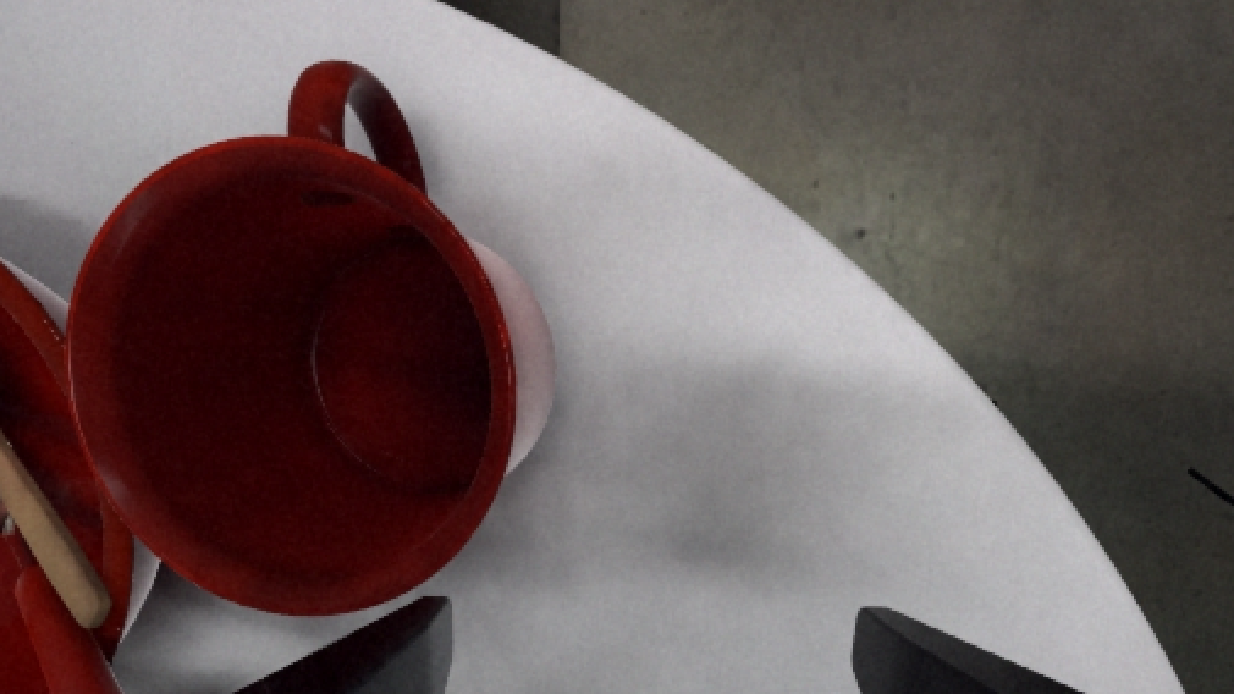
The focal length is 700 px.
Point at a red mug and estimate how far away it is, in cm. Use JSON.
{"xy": [318, 357], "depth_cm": 21.3}
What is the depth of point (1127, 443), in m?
0.86
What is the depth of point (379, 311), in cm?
20.8
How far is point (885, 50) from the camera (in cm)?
81.3
